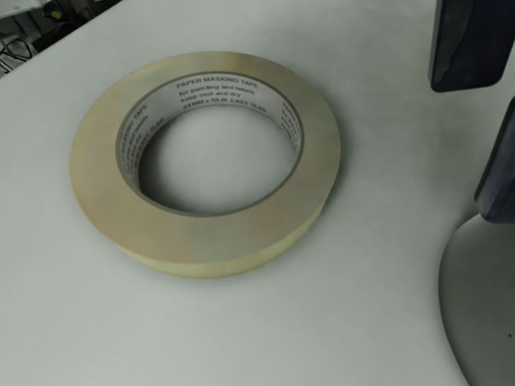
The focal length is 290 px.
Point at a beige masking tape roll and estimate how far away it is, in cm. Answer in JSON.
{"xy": [197, 80], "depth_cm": 15.4}
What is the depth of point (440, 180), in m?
0.160
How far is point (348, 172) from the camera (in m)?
0.156
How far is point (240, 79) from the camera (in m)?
0.157
